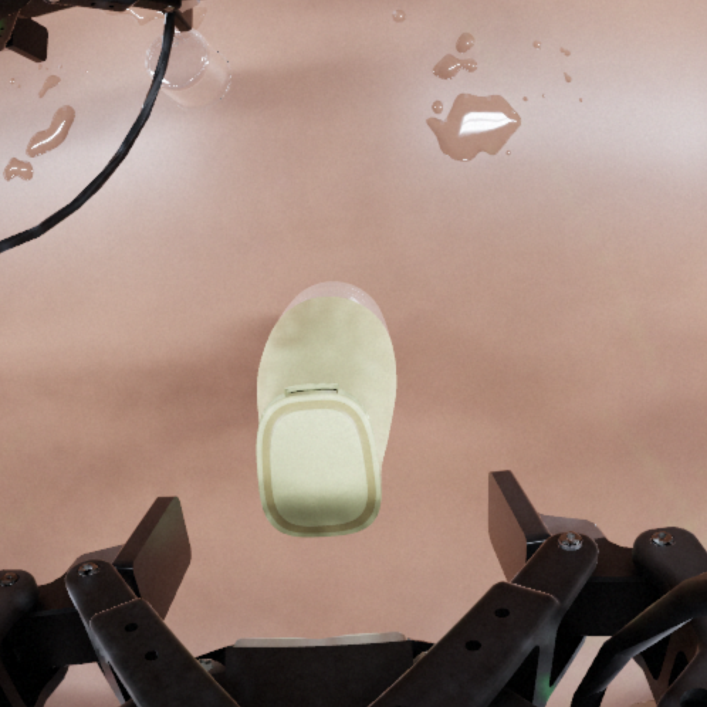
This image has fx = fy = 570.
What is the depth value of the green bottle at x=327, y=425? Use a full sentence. Looking through the camera, the green bottle at x=327, y=425 is about 17.7 centimetres away.
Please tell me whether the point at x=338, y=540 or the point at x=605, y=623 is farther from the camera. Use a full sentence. Comparing the point at x=605, y=623 and the point at x=338, y=540, the more distant object is the point at x=338, y=540.
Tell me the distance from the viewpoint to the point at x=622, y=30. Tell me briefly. The camera depth at the point at x=622, y=30 is 34.8 centimetres.
